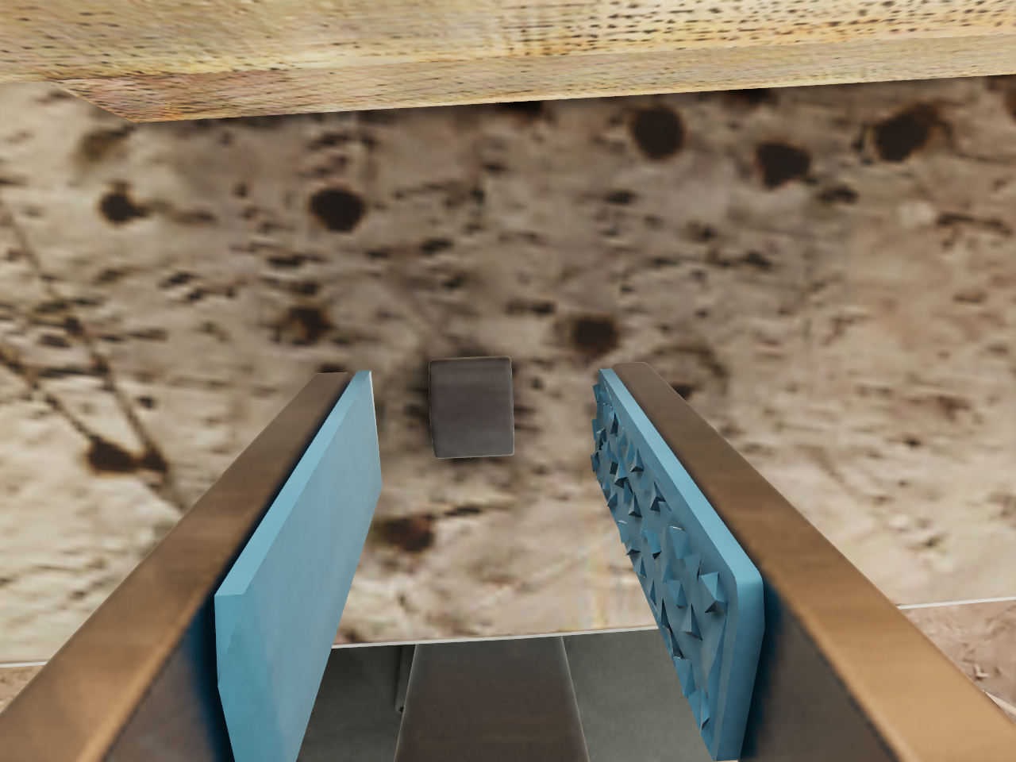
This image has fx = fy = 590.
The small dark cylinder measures 1.6 centimeters across.
